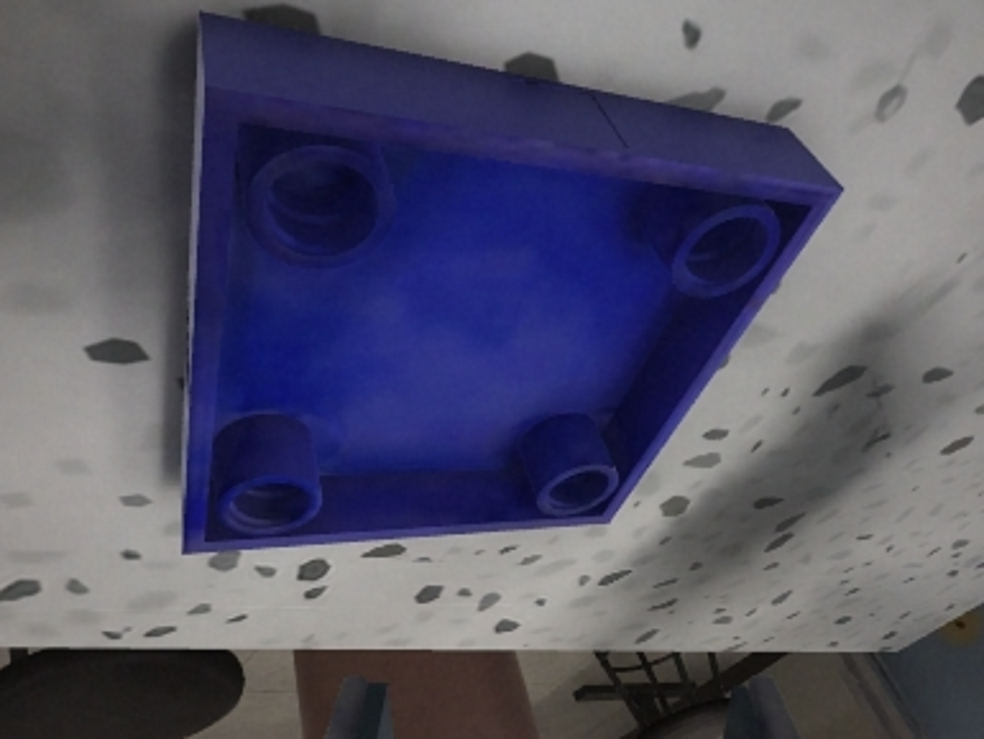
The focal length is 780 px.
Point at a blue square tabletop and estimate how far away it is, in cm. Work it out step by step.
Position in the image: (474, 295)
Edge pixels: (189, 282), (761, 305)
Size in the image = √((761 − 189)² + (305 − 282)²) = 572 px
Physical size ≈ 16.2 cm
Distance from the camera = focal length × physical size / size in the image = 780 × 16.2 / 572 = 22.1 cm
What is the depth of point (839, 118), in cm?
23.5
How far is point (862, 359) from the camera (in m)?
0.342
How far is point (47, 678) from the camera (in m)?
0.922
